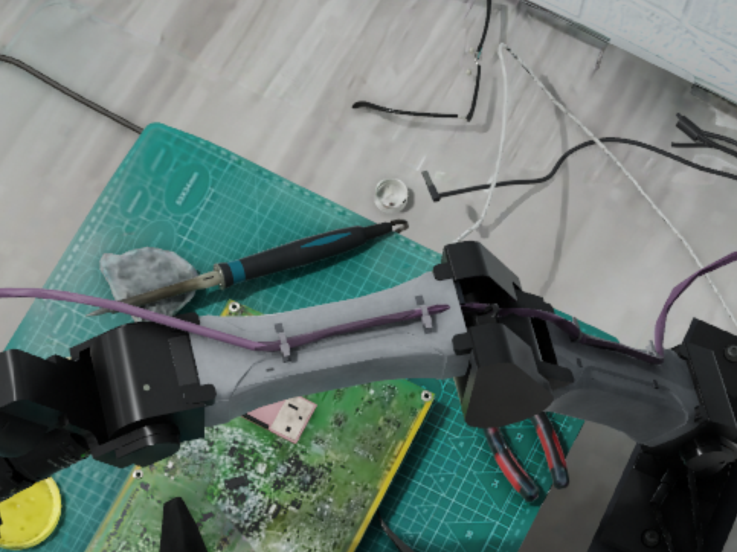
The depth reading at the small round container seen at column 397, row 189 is 8 feet.
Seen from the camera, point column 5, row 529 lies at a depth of 7 feet.
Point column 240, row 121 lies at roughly 8 feet from the camera.
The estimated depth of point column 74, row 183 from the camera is 8 feet.
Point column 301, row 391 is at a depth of 6 feet.
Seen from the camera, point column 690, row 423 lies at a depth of 6 feet.
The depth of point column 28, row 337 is 7 feet.
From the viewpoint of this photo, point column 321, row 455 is 7 feet away.
